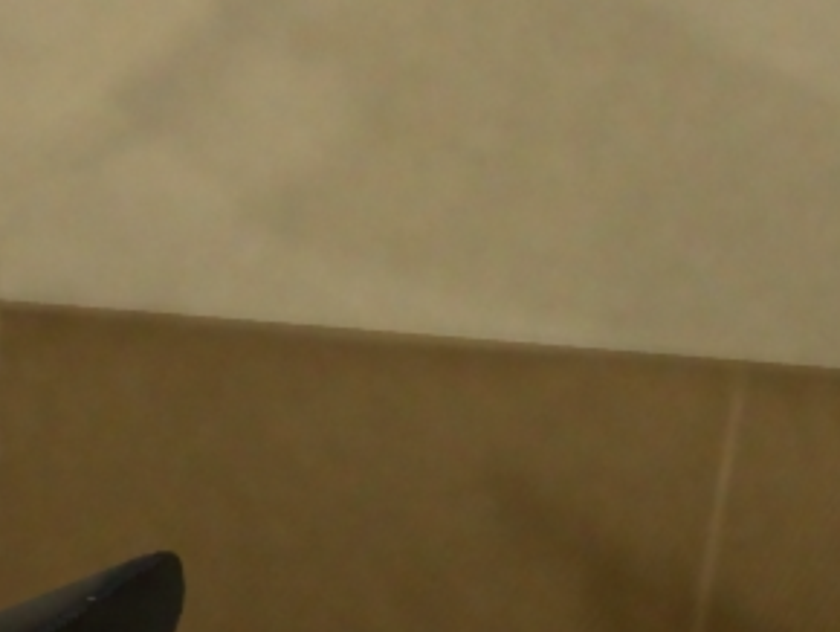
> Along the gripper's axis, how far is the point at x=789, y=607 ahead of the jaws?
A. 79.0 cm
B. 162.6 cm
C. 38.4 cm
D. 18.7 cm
C
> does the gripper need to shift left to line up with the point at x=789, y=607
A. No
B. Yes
A
